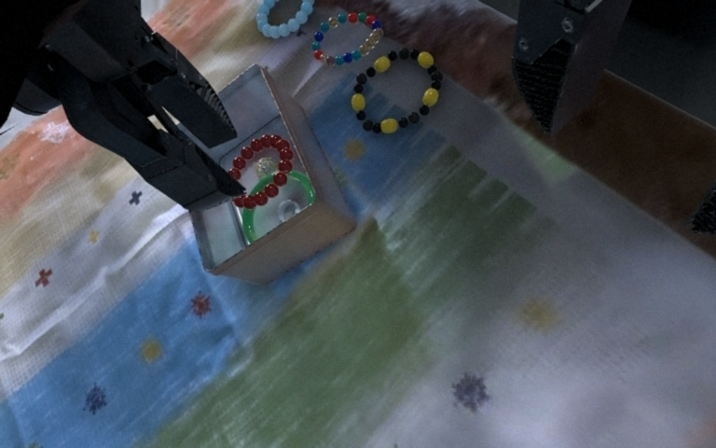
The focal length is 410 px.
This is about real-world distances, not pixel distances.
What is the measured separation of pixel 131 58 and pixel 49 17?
20.8 centimetres

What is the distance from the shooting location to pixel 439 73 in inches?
13.31

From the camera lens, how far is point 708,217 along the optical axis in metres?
0.145

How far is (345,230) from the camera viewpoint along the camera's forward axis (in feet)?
1.073

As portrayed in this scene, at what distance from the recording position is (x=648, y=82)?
58.9cm

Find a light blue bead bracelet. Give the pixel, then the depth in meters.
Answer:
(291, 26), 0.425 meters

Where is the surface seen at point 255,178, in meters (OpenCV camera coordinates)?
(-0.097, -0.043, 0.391)

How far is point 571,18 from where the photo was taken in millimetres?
129

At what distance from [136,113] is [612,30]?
21.3cm

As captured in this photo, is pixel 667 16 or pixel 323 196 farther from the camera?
pixel 667 16

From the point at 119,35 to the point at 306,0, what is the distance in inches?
11.47

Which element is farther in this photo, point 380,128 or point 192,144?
point 380,128

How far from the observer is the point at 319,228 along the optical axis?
0.307 metres

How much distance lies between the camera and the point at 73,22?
0.515 feet

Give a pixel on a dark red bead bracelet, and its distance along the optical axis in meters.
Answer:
[250, 202], 0.360 meters

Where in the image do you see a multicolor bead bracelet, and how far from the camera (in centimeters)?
(339, 62), 38.3 centimeters

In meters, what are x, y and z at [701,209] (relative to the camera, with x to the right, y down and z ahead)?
(0.119, -0.005, 0.143)

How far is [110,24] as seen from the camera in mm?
180

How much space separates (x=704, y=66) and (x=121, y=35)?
71.8 cm

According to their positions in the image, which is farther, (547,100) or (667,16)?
(667,16)
